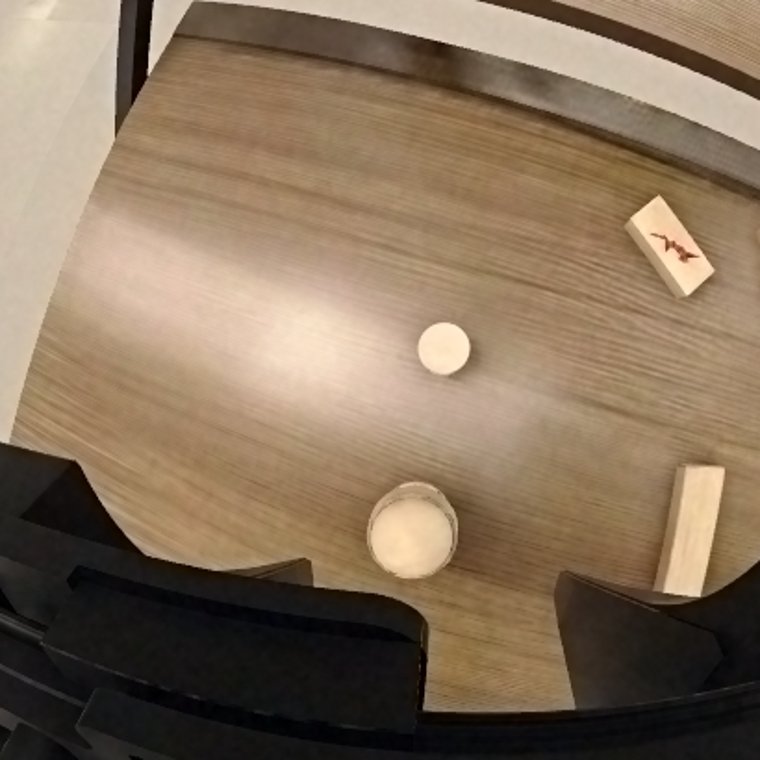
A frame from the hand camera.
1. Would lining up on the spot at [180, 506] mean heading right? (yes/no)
No
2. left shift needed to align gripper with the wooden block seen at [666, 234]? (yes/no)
No
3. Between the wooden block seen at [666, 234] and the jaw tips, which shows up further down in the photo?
The jaw tips
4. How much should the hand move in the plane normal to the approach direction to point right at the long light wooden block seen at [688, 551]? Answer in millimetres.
Right: 162 mm; down: 118 mm
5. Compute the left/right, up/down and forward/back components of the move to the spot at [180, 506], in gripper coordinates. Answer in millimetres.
Left: 170 mm; down: 112 mm; forward: 129 mm
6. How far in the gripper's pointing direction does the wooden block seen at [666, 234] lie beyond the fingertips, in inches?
~8.6 in
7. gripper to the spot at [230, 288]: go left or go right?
Left
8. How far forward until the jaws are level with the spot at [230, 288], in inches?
~8.1 in
